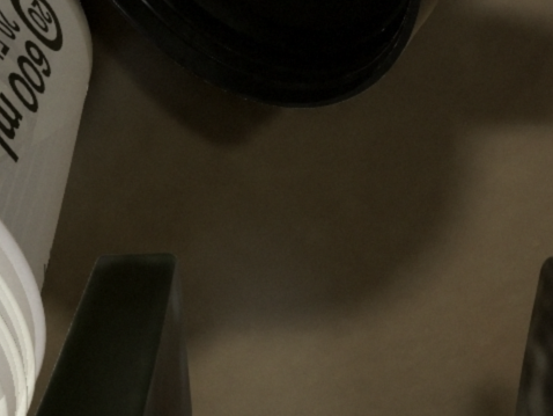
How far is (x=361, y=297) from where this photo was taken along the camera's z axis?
0.953ft

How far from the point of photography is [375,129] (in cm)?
24.9

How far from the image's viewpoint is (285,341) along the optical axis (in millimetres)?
303

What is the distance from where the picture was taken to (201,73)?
20.1 centimetres

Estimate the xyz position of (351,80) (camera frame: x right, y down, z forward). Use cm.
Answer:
(1.7, -2.9, 17.8)

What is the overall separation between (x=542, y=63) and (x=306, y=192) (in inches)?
3.31

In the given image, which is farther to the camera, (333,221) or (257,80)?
(333,221)

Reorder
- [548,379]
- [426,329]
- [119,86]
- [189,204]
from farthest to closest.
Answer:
[426,329]
[189,204]
[119,86]
[548,379]

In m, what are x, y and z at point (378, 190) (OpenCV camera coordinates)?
(0.034, -0.006, 0.263)

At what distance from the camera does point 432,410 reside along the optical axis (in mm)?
328

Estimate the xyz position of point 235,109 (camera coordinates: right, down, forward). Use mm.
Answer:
(-13, -30, 245)

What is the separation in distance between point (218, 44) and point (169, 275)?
0.475 feet

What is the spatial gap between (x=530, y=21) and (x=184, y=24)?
0.329 ft

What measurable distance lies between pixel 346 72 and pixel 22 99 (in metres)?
0.072

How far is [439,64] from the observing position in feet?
0.777

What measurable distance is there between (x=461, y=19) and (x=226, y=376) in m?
0.165

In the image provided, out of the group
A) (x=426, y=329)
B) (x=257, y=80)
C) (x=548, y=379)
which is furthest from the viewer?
(x=426, y=329)

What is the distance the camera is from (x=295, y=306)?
29.2cm

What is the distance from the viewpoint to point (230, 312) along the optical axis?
29.4cm

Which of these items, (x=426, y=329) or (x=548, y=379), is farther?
(x=426, y=329)

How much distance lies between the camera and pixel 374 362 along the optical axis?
310 mm

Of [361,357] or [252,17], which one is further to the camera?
[361,357]

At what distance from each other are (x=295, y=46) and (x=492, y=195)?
0.102m
